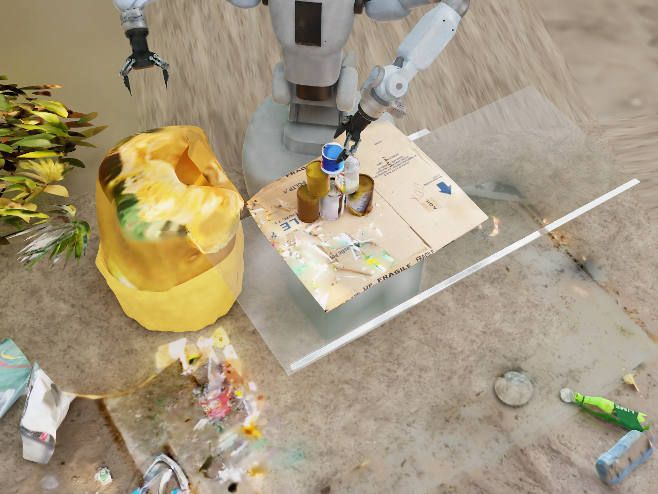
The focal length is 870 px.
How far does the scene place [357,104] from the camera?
3299 millimetres

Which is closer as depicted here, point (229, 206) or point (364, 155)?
point (229, 206)

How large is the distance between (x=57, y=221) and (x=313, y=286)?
837 millimetres

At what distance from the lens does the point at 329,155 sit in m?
2.591

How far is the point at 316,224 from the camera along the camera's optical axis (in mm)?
2717

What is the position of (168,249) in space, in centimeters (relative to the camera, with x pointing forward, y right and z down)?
(264.3, -48.5, 0.9)

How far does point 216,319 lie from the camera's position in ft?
9.932

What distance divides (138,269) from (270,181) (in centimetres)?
62.5

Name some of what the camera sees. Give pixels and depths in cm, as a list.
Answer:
- yellow sack (173, 193): 260.1 cm
- green plastic bottle (634, 417): 280.7 cm
- flattened brown cardboard (413, 217): 273.6 cm

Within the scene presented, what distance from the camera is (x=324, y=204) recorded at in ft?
8.787

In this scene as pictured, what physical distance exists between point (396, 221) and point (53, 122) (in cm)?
125.2

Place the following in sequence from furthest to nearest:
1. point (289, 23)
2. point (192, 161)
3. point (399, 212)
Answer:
point (192, 161)
point (399, 212)
point (289, 23)

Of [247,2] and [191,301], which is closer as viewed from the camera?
[247,2]

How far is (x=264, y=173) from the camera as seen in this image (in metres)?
3.109

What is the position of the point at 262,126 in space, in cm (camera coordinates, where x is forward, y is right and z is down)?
(323.1, -24.6, -44.6)

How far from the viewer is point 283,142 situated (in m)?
3.164

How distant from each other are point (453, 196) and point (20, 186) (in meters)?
1.424

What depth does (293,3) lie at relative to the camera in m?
2.517
